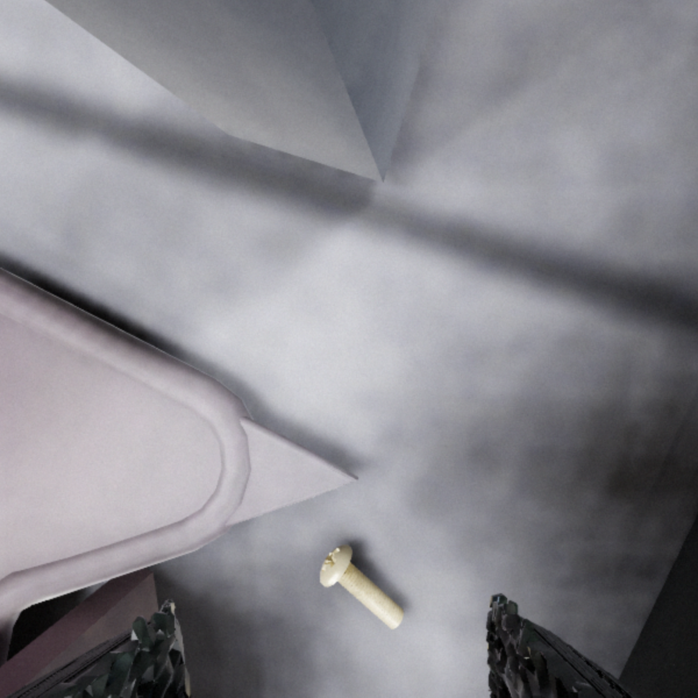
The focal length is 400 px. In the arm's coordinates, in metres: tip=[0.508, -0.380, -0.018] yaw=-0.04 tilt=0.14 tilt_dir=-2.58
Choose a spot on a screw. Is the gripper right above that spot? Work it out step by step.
Screw: pixel (379, 606)
Where the gripper would land: (377, 475)
Error right in the image: about 0.001 m
Error up in the image: about -0.036 m
Image right, in the arm's axes = (cos(yaw), sin(yaw)) = (cos(-0.04), sin(-0.04)) = (0.999, -0.040)
Image up, in the arm's axes = (-sin(yaw), cos(yaw)) = (0.040, 0.999)
Move = error right * image right + error up * image up = 0.001 * (0.999, -0.040) + (-0.036) * (0.040, 0.999) = (0.000, -0.036) m
Target = tip + move = (0.508, -0.380) + (0.000, -0.036) = (0.508, -0.416) m
Length of the move = sqrt(0.000^2 + (-0.036)^2) = 0.036 m
Lined up (within 0.02 m)? 0.036 >= 0.02, so no
